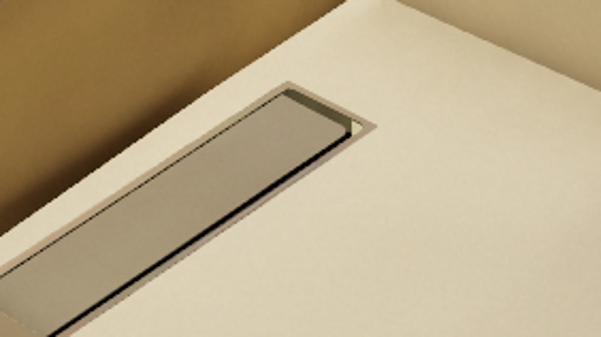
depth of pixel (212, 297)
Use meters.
3.00m
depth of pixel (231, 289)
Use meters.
3.00m
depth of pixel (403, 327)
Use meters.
2.93m
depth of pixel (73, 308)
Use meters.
3.01m
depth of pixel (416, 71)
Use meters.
3.28m
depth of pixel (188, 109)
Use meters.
3.26m
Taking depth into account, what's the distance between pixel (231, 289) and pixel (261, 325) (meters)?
0.07m
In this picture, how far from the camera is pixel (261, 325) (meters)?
2.95m
